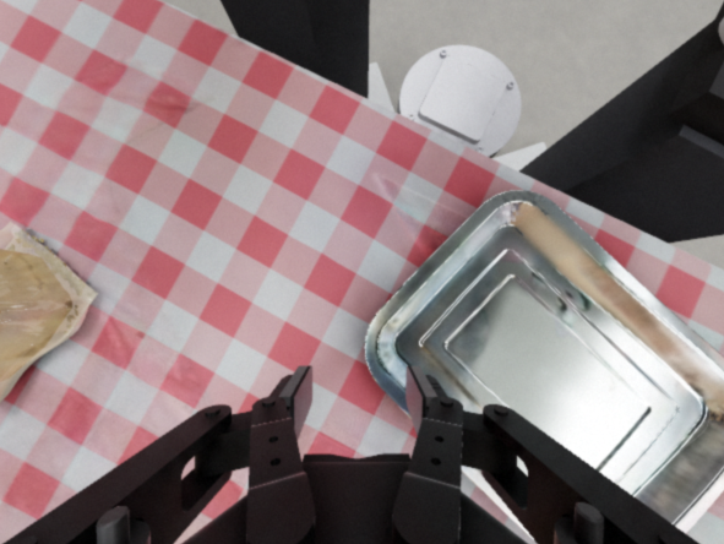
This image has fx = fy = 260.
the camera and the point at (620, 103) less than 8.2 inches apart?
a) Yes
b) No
b
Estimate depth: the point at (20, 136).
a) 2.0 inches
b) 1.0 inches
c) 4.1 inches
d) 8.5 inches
d
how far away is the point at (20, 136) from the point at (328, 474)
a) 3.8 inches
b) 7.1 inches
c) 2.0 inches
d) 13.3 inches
d
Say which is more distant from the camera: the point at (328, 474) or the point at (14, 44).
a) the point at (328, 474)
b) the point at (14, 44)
b
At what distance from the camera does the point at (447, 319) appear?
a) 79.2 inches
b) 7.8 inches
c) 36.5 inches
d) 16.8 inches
b
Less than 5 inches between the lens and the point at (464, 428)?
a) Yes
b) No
a
